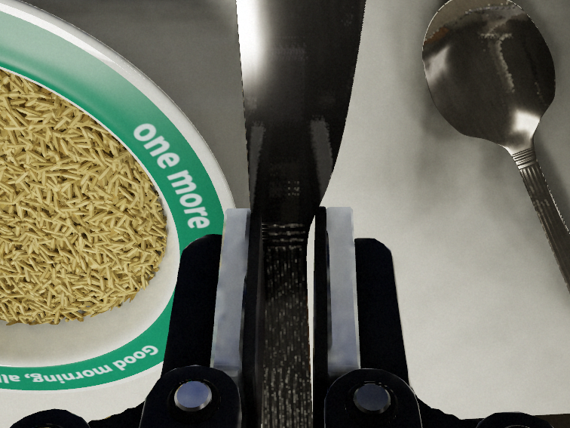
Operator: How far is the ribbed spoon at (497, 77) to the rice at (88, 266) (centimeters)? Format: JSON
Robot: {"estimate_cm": 15.2}
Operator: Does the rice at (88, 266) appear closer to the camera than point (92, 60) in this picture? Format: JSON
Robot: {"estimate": false}
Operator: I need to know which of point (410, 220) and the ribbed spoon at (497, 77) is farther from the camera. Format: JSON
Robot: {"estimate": "point (410, 220)"}
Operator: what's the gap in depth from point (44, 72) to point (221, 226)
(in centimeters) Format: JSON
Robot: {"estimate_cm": 3.3}
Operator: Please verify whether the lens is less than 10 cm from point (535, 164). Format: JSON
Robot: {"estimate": false}
